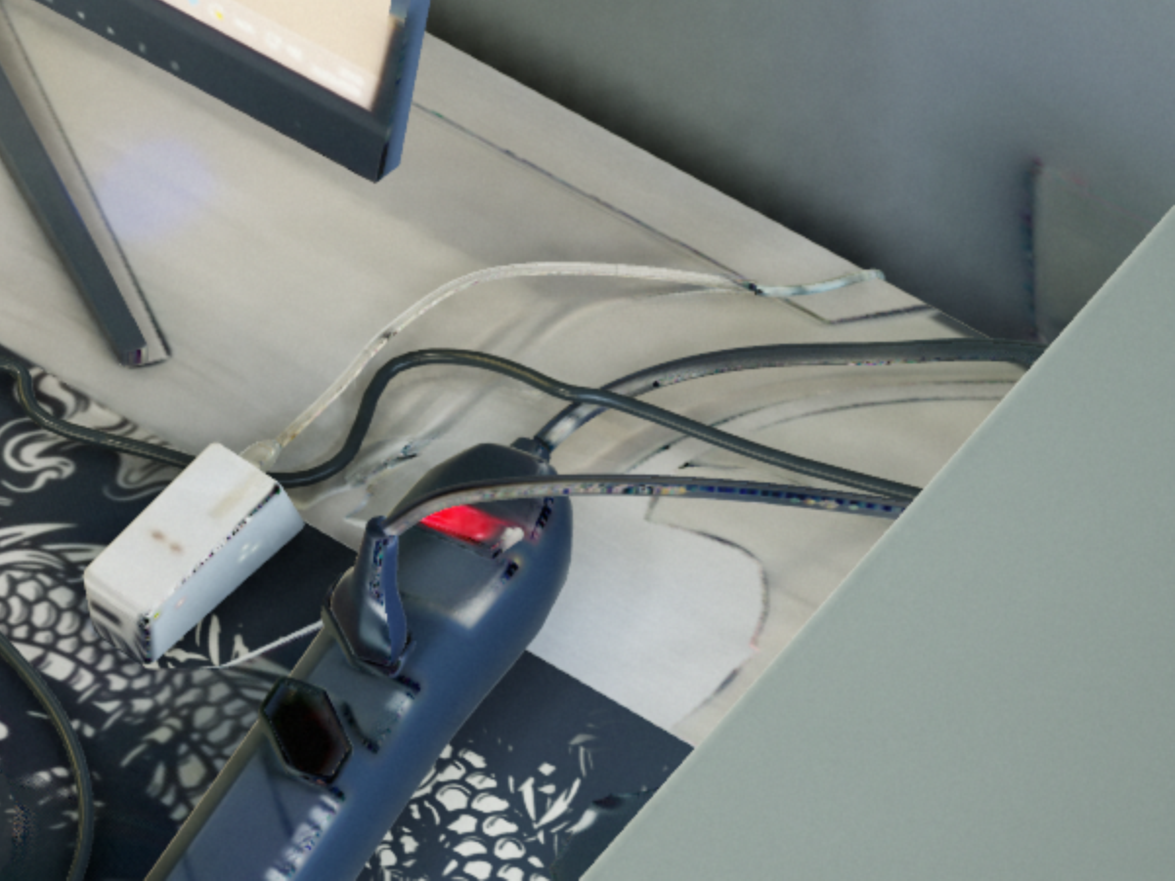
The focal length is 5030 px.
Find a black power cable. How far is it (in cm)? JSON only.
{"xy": [630, 381], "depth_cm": 152.7}
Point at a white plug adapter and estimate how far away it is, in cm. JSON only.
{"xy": [208, 518], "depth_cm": 147.7}
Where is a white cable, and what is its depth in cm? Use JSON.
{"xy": [628, 272], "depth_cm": 157.3}
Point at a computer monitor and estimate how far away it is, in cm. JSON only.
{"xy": [298, 77], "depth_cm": 149.2}
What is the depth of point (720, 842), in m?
0.919
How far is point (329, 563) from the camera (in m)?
1.507
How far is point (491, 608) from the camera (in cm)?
145.0
